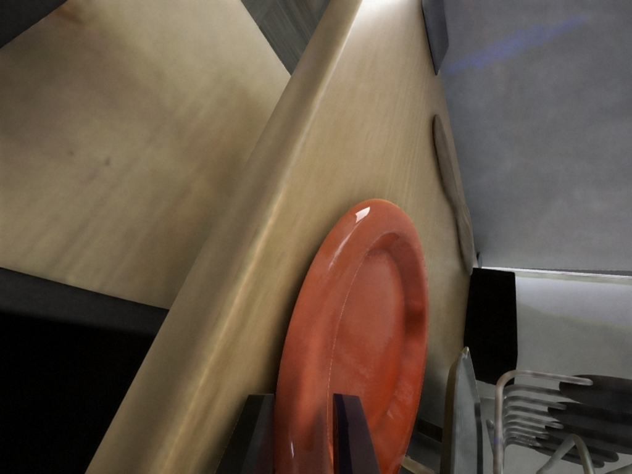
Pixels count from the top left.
What's the spatial distance between the point at (x=318, y=352) and the point at (x=300, y=371) (centimeters)?
0.7

The wooden stick at (x=466, y=232) and the grey slab at (x=460, y=402): which of them is farther from the lens?
wooden stick

Camera-to-point at (x=232, y=54) range (centimeters)?
29.0

